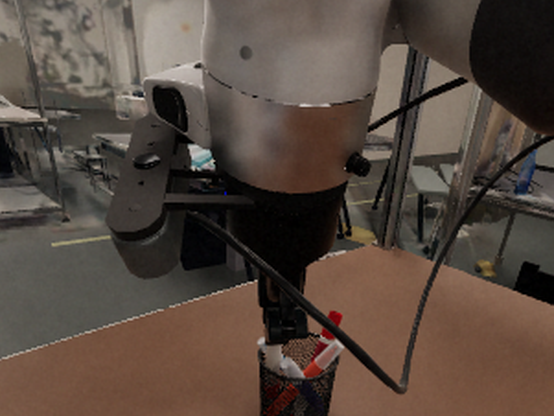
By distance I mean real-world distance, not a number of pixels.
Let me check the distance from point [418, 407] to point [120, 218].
434 mm
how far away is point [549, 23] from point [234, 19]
113 mm
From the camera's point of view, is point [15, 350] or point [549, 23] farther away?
point [15, 350]
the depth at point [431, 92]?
292 mm
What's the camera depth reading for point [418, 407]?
445 mm
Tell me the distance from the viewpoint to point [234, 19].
176 mm
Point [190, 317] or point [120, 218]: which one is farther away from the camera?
point [190, 317]
